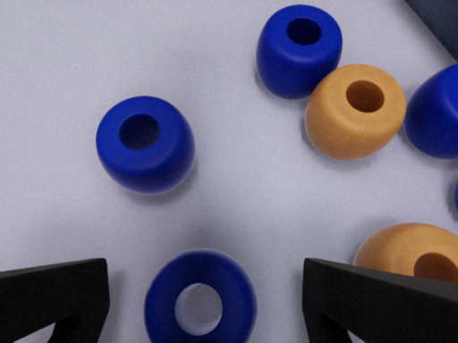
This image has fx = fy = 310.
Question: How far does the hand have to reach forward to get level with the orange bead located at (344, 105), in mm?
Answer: About 16 mm.

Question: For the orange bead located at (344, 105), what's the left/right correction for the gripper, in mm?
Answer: Right 39 mm.

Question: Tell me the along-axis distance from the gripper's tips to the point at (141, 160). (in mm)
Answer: About 7 mm.

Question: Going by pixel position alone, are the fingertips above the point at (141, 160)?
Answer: No.

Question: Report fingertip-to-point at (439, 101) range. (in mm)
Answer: About 84 mm.

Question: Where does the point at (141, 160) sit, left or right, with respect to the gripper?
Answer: Left.

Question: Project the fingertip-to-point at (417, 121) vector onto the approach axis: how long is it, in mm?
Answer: About 25 mm.

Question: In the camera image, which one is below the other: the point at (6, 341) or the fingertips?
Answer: The point at (6, 341).

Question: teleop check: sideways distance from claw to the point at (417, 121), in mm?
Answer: Right 65 mm.

